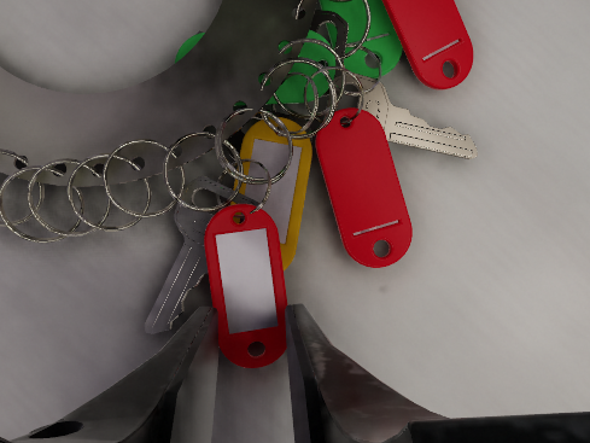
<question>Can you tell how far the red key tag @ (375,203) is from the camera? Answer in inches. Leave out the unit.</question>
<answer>5.9</answer>
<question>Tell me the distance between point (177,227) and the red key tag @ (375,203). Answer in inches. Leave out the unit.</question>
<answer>2.4</answer>
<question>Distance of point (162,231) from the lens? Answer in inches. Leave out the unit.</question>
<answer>6.1</answer>
